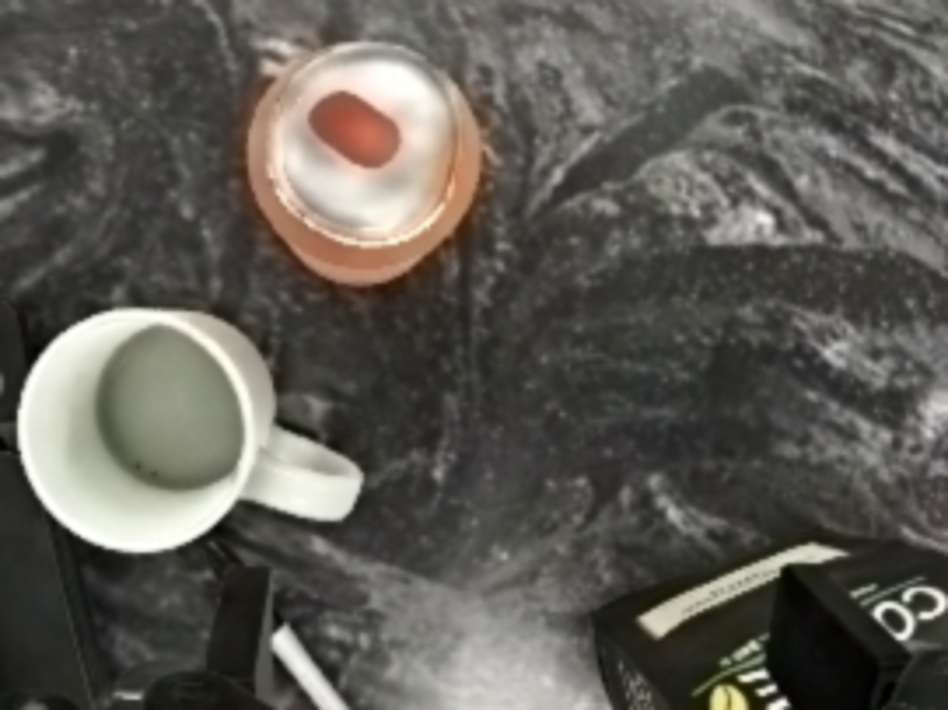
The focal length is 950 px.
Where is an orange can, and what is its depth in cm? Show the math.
Location: (400, 134)
Opposite edges: (290, 68), (438, 244)
Size in pixels = √((438 - 290)² + (244 - 68)²) = 230 px
True size ≈ 6.2 cm
Distance = focal length · true size / size in pixels = 950 · 6.2 / 230 = 25.6 cm
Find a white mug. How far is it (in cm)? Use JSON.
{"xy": [145, 410], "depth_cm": 39.6}
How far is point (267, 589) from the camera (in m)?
0.143
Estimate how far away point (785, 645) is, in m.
0.149
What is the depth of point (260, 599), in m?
0.139
